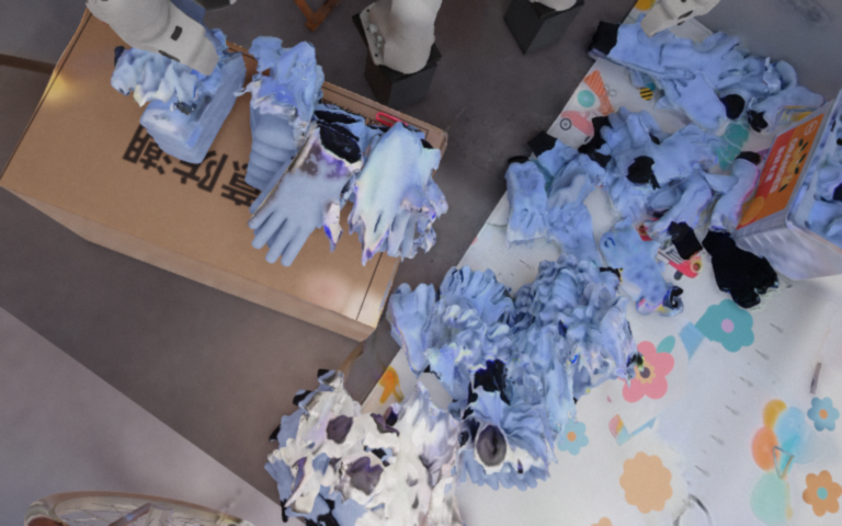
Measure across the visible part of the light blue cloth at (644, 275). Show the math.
Physical size: about 31.5 cm
Edges: (617, 221), (664, 316)
Apparent size = sqrt((664 - 617)^2 + (316 - 221)^2) = 106 px
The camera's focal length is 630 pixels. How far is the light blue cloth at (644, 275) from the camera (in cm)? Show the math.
Depth = focal length * physical size / apparent size = 630 * 31.5 / 106 = 187.2 cm
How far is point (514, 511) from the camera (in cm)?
171.1
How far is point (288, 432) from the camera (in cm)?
157.6
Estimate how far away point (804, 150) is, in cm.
183.4
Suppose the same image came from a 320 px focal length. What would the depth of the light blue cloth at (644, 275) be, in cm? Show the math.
Depth = focal length * physical size / apparent size = 320 * 31.5 / 106 = 95.1 cm
